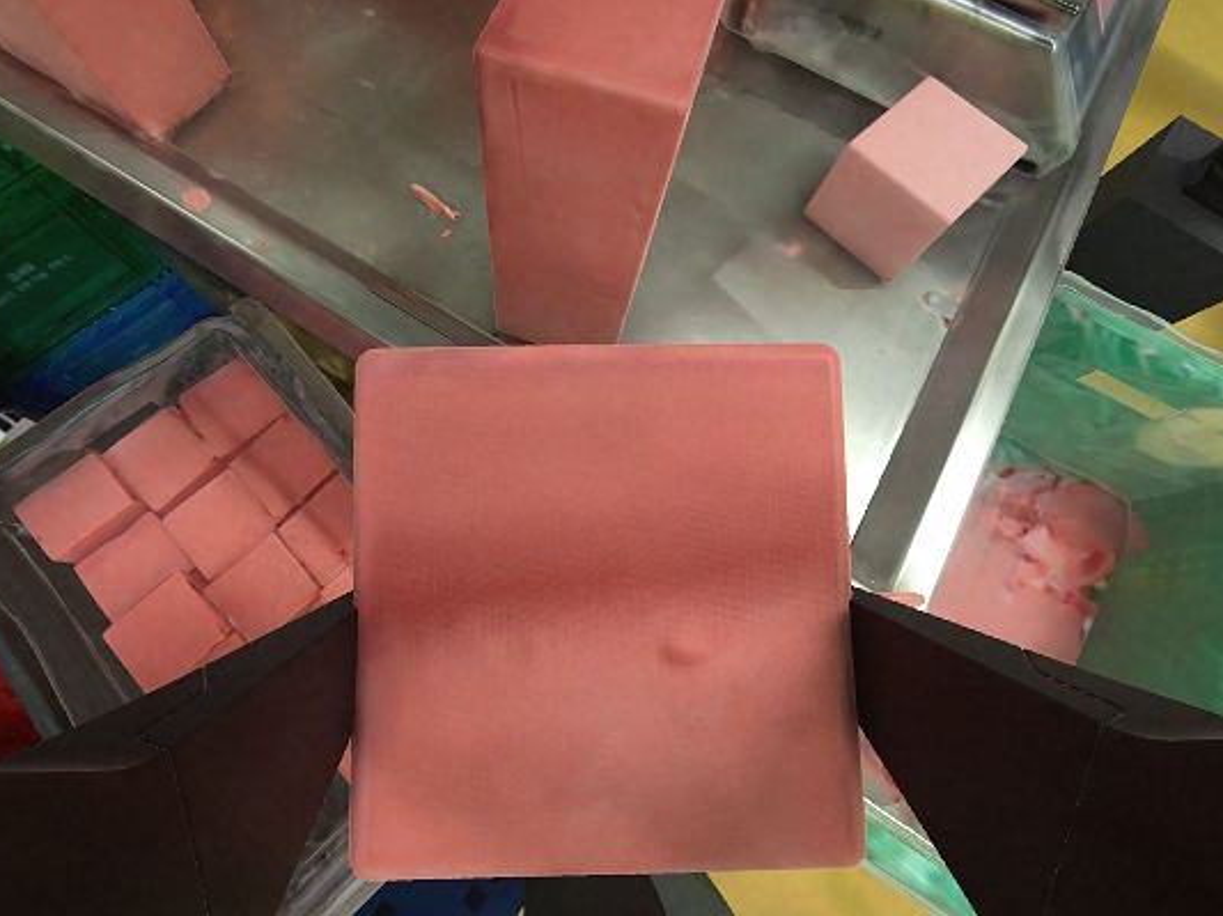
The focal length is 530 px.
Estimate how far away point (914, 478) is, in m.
0.362
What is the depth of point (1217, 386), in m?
0.477
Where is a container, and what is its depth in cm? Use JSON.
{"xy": [83, 685], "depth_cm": 48.7}
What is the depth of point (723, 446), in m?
0.093
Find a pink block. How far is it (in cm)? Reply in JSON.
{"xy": [572, 639], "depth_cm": 9.0}
